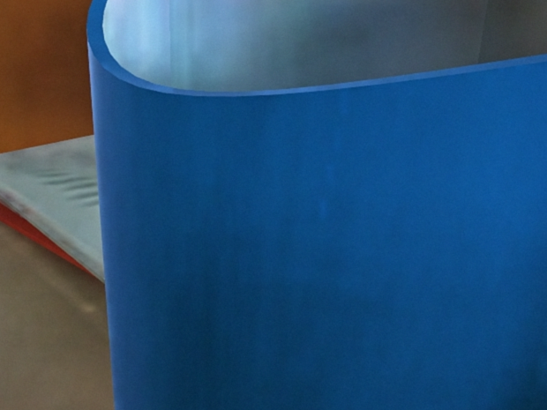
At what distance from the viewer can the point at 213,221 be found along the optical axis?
0.203 feet

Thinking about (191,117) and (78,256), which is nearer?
(191,117)

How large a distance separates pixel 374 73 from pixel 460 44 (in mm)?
14

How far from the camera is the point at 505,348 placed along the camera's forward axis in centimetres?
6.1

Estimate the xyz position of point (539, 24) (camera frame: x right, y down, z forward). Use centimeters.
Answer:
(3.7, -2.5, 10.6)

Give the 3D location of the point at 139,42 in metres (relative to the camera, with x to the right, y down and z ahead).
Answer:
(-0.017, -0.020, 0.094)

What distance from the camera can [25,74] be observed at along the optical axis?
1.053 meters

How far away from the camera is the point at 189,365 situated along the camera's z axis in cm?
7.1

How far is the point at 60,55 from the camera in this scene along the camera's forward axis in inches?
42.32

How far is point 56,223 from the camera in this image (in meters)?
0.251

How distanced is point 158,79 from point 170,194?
0.040 meters

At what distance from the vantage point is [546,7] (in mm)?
105

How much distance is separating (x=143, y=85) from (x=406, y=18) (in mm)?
62

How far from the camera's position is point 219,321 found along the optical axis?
0.066m

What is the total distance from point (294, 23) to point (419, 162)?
0.212 ft

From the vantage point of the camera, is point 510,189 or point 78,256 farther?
point 78,256

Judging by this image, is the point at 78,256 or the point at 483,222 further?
the point at 78,256

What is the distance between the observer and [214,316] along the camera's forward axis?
0.066 m

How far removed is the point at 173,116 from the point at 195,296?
0.053ft

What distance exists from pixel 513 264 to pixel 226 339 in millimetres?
25

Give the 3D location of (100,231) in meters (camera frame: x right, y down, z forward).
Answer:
(-0.057, 0.009, 0.246)
